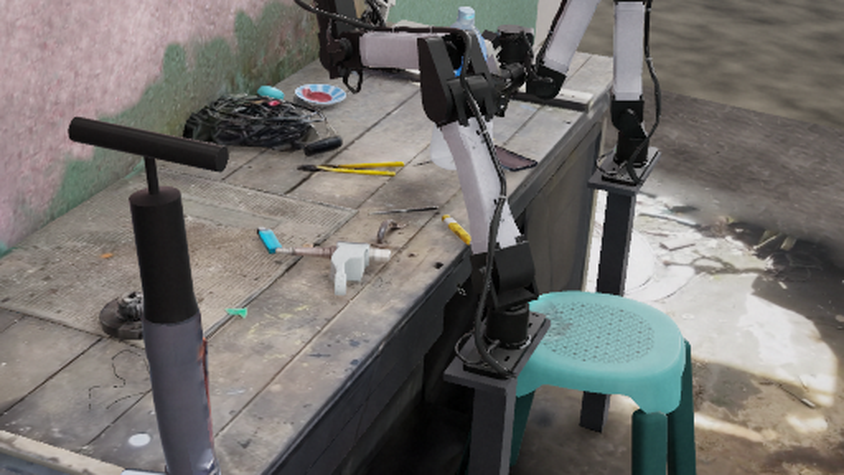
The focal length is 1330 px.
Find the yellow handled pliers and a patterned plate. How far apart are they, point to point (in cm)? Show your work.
Yellow handled pliers: pixel (327, 167), depth ~ 255.6 cm
Patterned plate: pixel (315, 98), depth ~ 290.5 cm
Gap across the image ~ 17.7 cm
Depth gap = 290.5 - 255.6 = 34.9 cm
Distance = sqrt(gap across the image**2 + depth gap**2) = sqrt(17.7**2 + 34.9**2) = 39.1 cm
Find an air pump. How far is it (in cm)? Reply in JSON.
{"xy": [160, 211], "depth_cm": 141.1}
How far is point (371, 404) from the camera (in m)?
1.998
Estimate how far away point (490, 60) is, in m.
2.479
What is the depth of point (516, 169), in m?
2.586
